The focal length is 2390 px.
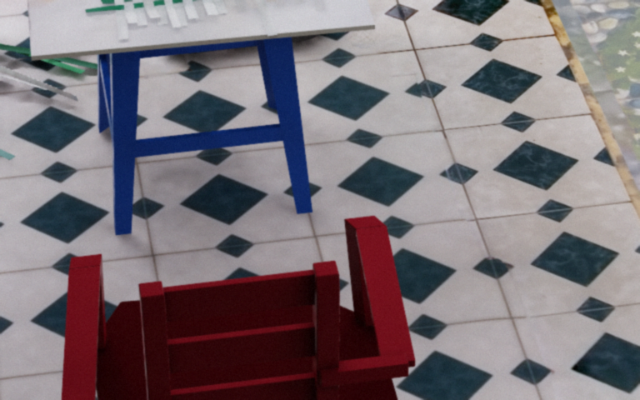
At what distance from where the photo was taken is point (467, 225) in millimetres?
4492

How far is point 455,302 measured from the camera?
4305 mm

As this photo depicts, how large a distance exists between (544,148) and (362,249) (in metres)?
1.157

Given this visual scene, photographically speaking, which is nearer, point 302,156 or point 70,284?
point 70,284

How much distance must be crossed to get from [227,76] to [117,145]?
23.19 inches

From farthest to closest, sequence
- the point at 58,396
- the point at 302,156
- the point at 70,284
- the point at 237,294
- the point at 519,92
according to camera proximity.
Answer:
the point at 519,92, the point at 302,156, the point at 58,396, the point at 70,284, the point at 237,294

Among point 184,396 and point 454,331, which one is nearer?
point 184,396

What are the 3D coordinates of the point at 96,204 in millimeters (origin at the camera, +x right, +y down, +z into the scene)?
(-429, 9, 4574)

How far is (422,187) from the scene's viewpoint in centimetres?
459.3

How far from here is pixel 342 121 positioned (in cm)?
478.5

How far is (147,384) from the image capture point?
3338mm

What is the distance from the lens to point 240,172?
4.648 m

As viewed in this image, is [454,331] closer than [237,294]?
No

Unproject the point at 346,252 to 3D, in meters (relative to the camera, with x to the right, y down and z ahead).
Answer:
(0.049, 0.098, 4.431)

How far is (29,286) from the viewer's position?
4372 mm

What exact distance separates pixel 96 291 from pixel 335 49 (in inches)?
60.09

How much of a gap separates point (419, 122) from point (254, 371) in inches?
47.40

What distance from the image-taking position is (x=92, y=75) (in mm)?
4944

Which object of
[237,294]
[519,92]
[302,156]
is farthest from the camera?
[519,92]

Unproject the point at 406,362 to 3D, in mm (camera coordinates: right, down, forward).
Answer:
(122, 231, 3383)

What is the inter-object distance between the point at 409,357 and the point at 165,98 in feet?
5.213

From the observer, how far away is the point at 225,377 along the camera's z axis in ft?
12.071

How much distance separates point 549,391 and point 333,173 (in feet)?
2.477
